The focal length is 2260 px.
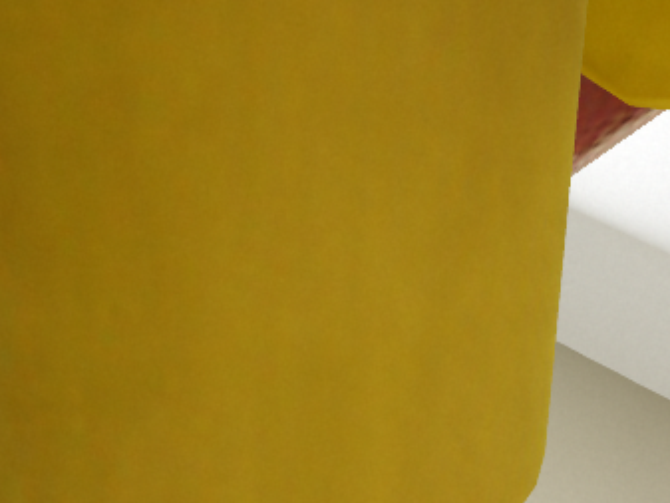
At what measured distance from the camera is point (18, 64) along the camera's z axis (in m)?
0.096

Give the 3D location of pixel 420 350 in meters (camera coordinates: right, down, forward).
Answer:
(0.004, 0.005, 0.106)

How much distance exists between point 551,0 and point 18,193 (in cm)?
2.6

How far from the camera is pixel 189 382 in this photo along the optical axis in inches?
4.04

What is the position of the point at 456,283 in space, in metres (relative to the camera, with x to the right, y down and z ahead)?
(0.006, 0.001, 0.106)

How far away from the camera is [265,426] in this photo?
10.4cm

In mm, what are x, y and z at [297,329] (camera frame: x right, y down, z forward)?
(-2, 4, 102)

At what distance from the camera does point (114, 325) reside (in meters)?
0.101

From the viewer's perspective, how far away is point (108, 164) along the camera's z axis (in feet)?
0.319

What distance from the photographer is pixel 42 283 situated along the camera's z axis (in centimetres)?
10.1

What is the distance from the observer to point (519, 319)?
0.111m

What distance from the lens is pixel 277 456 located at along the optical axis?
105 mm

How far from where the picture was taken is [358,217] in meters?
0.101
